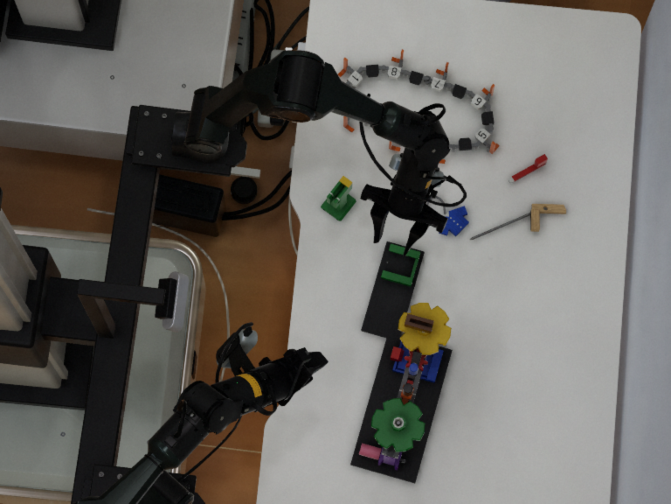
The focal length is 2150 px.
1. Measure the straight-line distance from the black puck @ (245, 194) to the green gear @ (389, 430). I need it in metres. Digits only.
1.11
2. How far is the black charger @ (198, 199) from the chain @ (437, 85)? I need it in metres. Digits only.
0.78
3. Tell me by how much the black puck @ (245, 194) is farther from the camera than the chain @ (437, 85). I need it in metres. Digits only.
0.72
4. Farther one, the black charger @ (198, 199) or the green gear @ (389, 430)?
black charger
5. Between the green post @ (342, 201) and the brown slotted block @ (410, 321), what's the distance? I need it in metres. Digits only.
0.29
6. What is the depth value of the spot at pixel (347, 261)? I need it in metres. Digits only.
3.73
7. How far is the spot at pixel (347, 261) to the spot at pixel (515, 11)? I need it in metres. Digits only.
0.55
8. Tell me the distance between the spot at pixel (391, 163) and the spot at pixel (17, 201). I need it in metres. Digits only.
1.25
